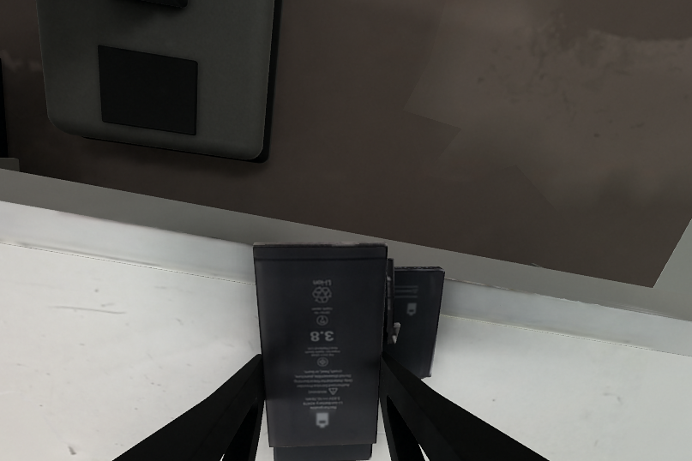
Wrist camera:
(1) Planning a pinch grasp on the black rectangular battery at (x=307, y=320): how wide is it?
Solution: Best guess: 1.9 inches.
